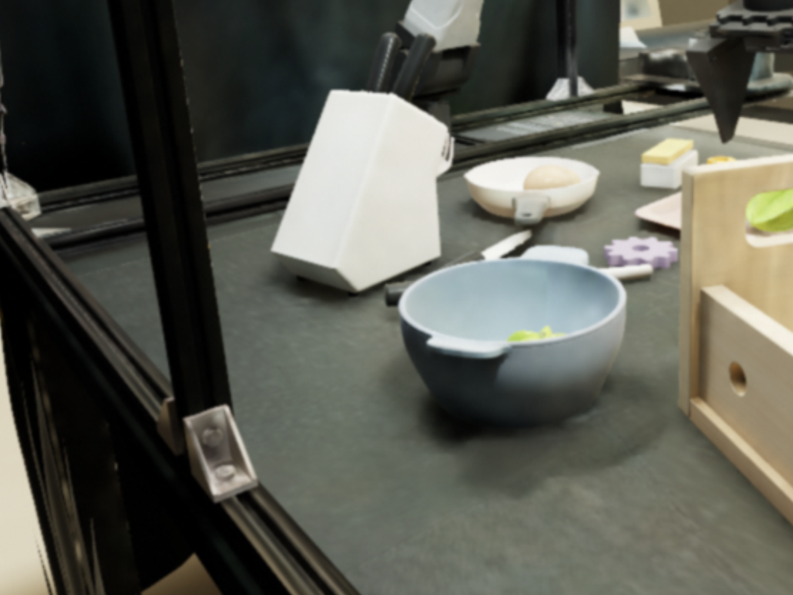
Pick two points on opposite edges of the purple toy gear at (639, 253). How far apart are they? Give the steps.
True span ≈ 5.3 cm
Edge pixels: (604, 253), (677, 253)
Apparent span = 677 - 604 = 73 px
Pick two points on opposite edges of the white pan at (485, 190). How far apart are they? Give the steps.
True span ≈ 11.1 cm
Edge pixels: (469, 191), (594, 191)
Apparent span = 594 - 469 = 125 px
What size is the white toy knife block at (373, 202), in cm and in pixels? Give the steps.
True span ≈ 14.1 cm
Edge pixels: (342, 289), (410, 104)
Apparent span = √((410 - 342)² + (289 - 104)²) = 197 px
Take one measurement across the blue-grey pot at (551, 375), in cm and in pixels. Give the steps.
True span ≈ 11.0 cm
Edge pixels: (413, 366), (626, 315)
Apparent span = √((626 - 413)² + (366 - 315)²) = 219 px
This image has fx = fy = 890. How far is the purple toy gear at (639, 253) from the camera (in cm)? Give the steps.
Depth = focal length × true span / apparent span = 890 × 5.3 / 73 = 64.6 cm
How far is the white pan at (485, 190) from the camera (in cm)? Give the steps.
Depth = focal length × true span / apparent span = 890 × 11.1 / 125 = 79.0 cm
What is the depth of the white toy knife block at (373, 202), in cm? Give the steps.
Depth = focal length × true span / apparent span = 890 × 14.1 / 197 = 63.7 cm
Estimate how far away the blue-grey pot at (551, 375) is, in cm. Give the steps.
Depth = focal length × true span / apparent span = 890 × 11.0 / 219 = 44.7 cm
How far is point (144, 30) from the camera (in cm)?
34.4
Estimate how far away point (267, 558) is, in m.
0.333
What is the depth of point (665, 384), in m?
0.481
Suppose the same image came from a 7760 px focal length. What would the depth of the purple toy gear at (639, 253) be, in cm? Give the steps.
Depth = focal length × true span / apparent span = 7760 × 5.3 / 73 = 563.4 cm
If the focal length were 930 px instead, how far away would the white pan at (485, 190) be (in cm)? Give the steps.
Depth = focal length × true span / apparent span = 930 × 11.1 / 125 = 82.6 cm
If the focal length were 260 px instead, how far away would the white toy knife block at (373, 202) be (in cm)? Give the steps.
Depth = focal length × true span / apparent span = 260 × 14.1 / 197 = 18.6 cm
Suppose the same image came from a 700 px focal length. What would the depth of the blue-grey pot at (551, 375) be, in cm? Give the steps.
Depth = focal length × true span / apparent span = 700 × 11.0 / 219 = 35.2 cm
